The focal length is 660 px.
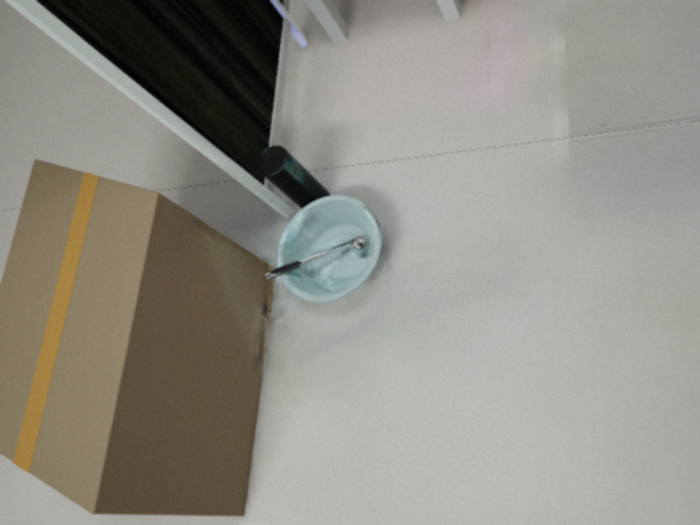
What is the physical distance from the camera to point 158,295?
1204mm

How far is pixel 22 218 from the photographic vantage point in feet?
4.451

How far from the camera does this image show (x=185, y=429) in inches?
49.30

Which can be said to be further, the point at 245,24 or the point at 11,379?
the point at 245,24

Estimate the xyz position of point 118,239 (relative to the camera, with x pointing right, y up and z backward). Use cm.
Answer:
(-42.6, 4.3, -122.1)

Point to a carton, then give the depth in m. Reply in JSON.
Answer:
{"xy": [159, 288], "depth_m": 1.210}

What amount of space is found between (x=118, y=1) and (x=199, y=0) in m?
0.255

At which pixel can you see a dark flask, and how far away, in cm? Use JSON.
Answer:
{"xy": [304, 194], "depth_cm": 150.7}

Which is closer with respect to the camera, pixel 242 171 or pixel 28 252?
pixel 28 252

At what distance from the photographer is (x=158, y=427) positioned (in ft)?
3.886

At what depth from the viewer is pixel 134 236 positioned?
3.960ft

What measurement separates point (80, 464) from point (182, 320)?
30.9cm

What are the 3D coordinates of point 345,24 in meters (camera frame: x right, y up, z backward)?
(-0.011, 0.626, -1.741)

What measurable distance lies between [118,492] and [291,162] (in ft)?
2.389

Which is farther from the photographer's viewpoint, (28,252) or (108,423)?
(28,252)

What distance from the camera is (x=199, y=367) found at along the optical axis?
1.301 meters

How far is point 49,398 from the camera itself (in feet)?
3.800

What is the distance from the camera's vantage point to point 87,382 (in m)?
1.135

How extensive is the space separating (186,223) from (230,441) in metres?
0.463

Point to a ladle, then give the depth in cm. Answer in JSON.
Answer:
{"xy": [362, 241], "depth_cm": 151.5}
